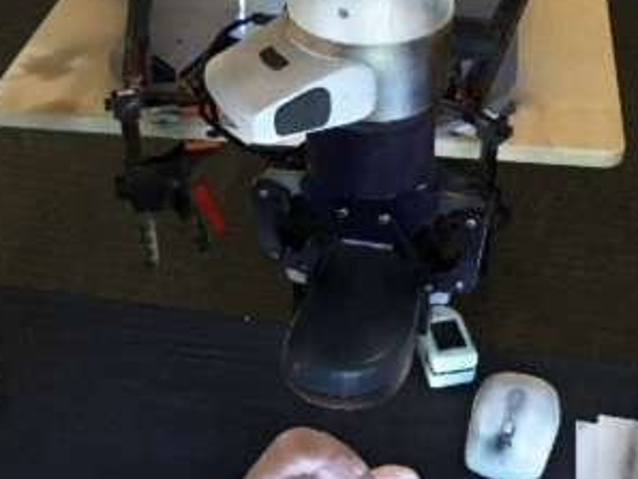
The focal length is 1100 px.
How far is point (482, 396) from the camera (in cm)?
81.5
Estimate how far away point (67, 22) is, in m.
1.345
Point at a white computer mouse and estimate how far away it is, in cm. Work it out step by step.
Location: (527, 413)
Edge pixels: (471, 419), (556, 436)
Size in the image = √((556 − 471)² + (436 − 419)²) = 87 px
Real size ≈ 6.2 cm
Distance from the camera = focal length × real size / size in the image = 1100 × 6.2 / 87 = 78.4 cm
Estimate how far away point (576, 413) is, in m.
0.835
